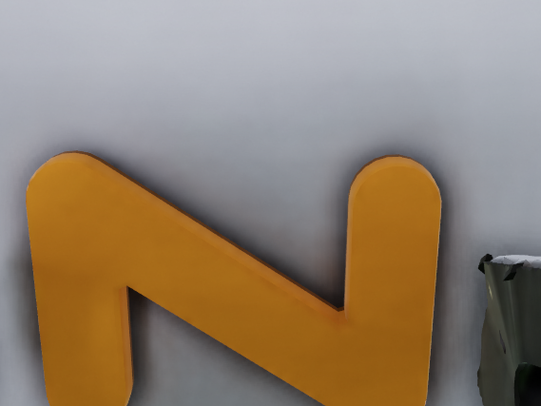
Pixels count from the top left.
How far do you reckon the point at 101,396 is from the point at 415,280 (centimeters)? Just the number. 3.7
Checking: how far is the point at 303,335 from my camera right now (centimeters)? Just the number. 8.9
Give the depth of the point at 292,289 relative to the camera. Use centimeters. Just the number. 8.9
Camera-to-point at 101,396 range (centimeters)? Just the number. 9.2
